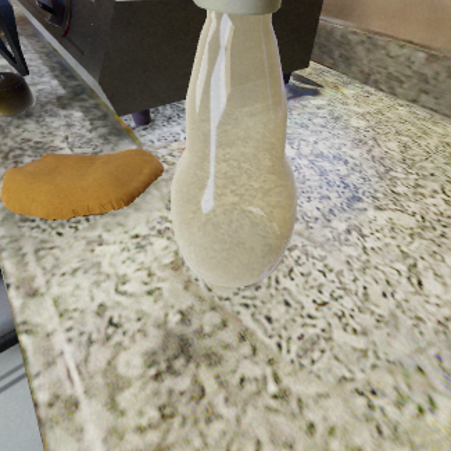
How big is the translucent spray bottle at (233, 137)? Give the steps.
Real size ≈ 14.8 cm
Endpoints: (233, 14), (233, 286)
Apparent size = 286 - 14 = 272 px
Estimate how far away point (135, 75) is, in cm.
27.6
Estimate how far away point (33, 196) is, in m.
0.216
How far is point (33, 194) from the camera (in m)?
0.216
